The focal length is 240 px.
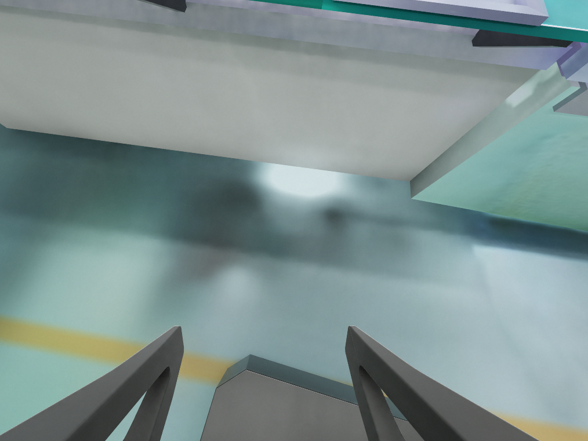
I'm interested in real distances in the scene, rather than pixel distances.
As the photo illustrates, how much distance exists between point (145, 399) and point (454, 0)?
0.51 metres

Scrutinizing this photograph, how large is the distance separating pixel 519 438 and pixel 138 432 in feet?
0.32

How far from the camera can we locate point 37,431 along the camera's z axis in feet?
0.13

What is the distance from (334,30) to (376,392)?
69.1cm

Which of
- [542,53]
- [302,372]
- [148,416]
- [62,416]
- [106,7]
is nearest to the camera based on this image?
[62,416]

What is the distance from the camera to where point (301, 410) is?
59.4 cm

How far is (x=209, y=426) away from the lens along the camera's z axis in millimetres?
548

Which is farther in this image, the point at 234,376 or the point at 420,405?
the point at 234,376

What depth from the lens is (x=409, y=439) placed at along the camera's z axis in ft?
2.01

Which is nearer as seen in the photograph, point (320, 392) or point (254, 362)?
point (320, 392)

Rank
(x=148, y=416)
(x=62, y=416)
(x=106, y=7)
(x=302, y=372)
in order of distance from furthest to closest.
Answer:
(x=302, y=372) > (x=106, y=7) > (x=148, y=416) > (x=62, y=416)

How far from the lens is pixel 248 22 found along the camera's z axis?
21.69 inches

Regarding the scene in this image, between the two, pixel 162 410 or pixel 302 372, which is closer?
pixel 162 410

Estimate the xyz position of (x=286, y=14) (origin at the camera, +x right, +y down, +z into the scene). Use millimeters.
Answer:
(-34, -456, 538)

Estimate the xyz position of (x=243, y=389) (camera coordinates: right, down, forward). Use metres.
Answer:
(-0.145, 0.433, 0.587)

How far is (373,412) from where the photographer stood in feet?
0.28

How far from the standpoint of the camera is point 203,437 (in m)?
0.54

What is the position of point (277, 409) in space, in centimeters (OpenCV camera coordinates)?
(-5.8, 47.4, 58.6)

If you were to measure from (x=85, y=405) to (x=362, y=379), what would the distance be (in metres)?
0.09

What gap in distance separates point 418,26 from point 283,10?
0.30m

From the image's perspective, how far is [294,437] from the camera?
573mm

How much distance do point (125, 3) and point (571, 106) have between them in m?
1.04

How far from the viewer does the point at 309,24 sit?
1.823 feet
